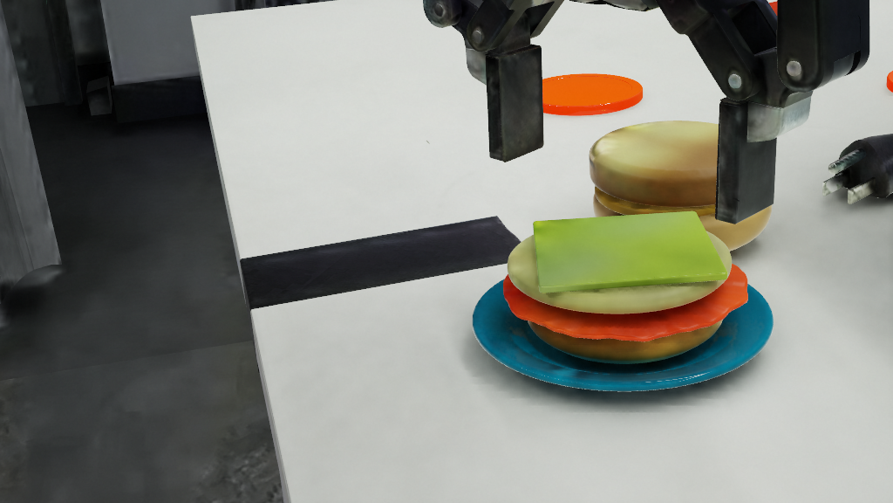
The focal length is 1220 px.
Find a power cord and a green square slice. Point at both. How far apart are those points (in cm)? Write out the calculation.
Power cord: at (864, 180), depth ≈ 51.5 cm
Green square slice: at (619, 264), depth ≈ 38.3 cm
Gap in the image plane ≈ 12.7 cm
Depth gap = 51.5 - 38.3 = 13.2 cm
Total distance = √(gap in the image plane² + depth gap²) = √(12.7² + 13.2²) = 18.3 cm
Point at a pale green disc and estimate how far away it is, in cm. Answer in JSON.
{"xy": [633, 304], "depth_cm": 36.6}
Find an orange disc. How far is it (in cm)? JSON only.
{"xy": [616, 92], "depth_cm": 66.8}
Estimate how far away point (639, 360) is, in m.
0.375
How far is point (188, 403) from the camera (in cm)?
196.3
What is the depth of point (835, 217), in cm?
49.8
